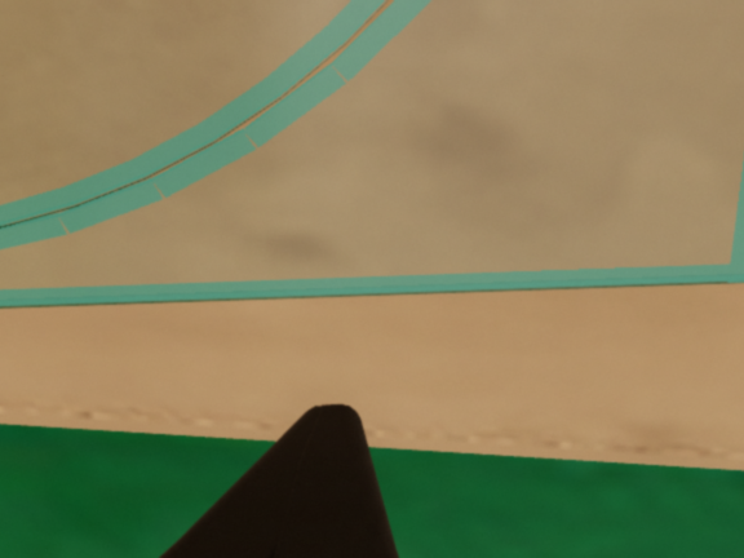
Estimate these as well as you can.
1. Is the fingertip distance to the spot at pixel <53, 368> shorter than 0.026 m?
No
